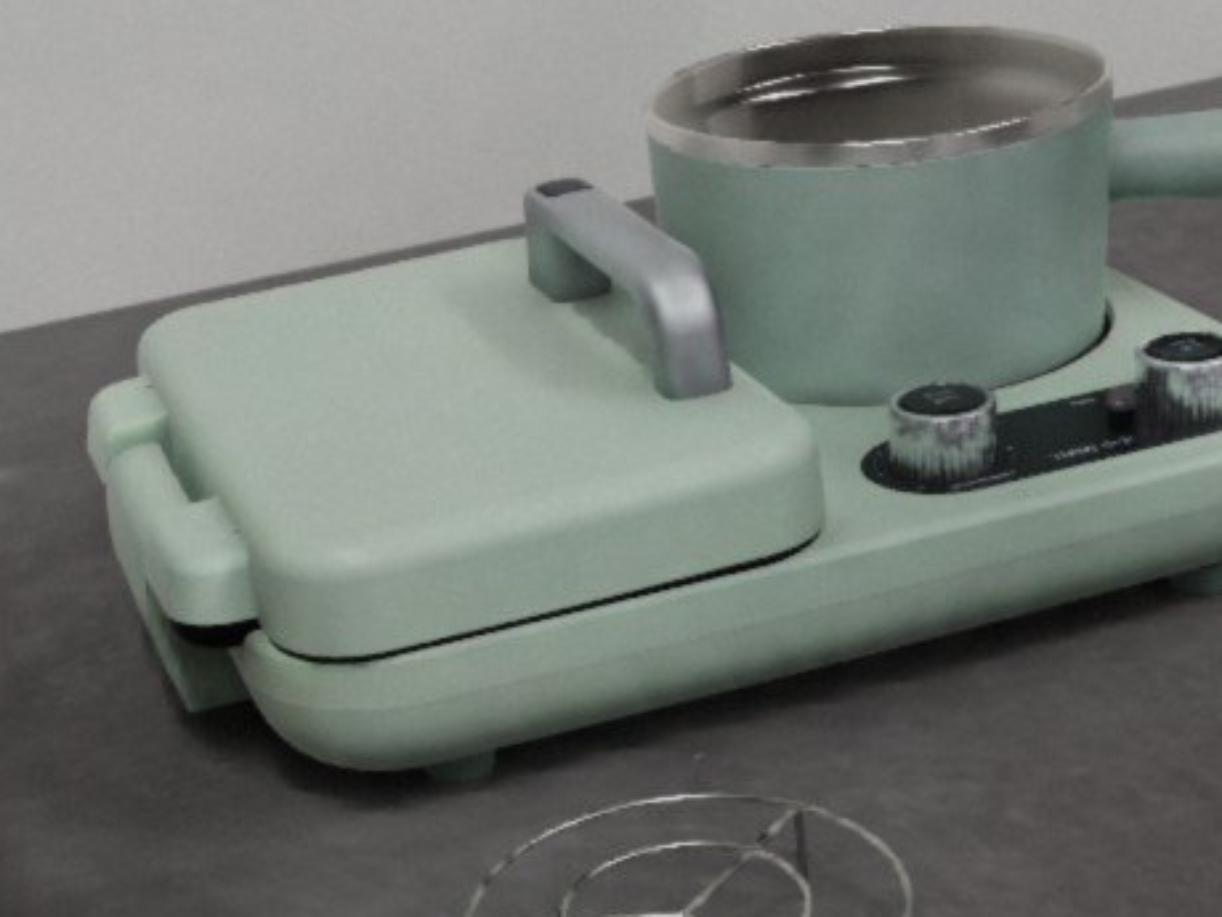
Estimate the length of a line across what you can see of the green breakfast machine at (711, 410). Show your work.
True size ≈ 13.6 cm
Edge pixels: (668, 236), (778, 677)
Apparent size = √((778 − 668)² + (677 − 236)²) = 455 px
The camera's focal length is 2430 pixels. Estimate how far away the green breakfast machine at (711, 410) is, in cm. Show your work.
Depth = focal length × true size / apparent size = 2430 × 13.6 / 455 = 72.6 cm
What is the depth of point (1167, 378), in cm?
75.2
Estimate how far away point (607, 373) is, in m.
0.75
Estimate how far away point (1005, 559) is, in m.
0.72
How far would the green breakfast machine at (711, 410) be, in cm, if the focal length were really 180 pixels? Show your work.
Depth = focal length × true size / apparent size = 180 × 13.6 / 455 = 5.4 cm
